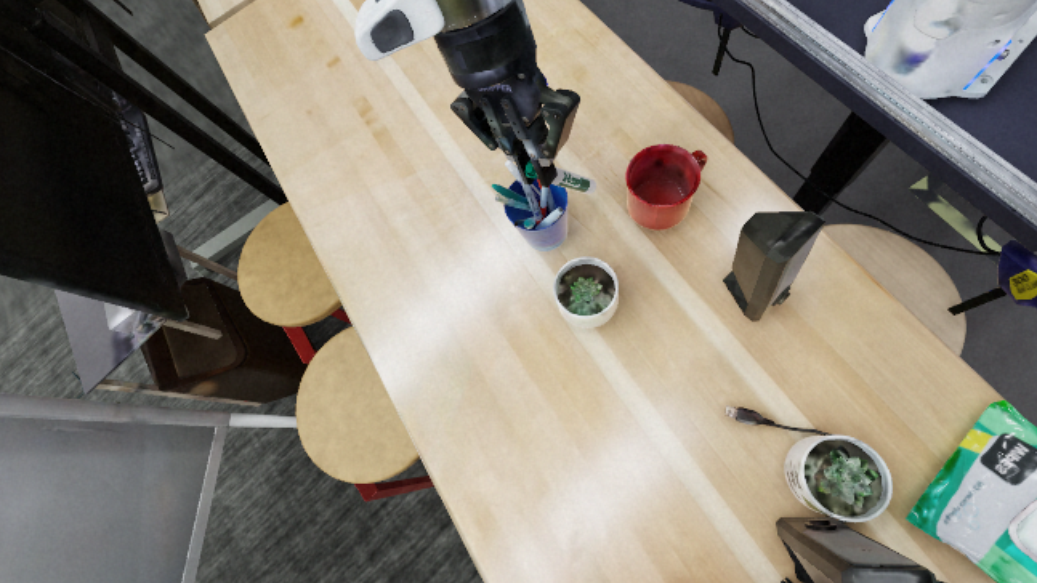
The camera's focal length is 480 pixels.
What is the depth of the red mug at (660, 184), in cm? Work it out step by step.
True span: about 10.8 cm
Edge pixels: (646, 227), (673, 145)
Span in pixels = sqrt((673 - 646)^2 + (227 - 145)^2) = 86 px
Distance = focal length * true span / span in pixels = 480 * 10.8 / 86 = 60.3 cm
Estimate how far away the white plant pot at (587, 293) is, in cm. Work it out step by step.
True span: about 9.0 cm
Edge pixels: (585, 256), (585, 327)
Span in pixels = 327 - 256 = 71 px
Distance = focal length * true span / span in pixels = 480 * 9.0 / 71 = 60.8 cm
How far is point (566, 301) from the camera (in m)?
0.612
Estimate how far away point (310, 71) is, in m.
0.885
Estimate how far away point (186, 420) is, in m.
1.362
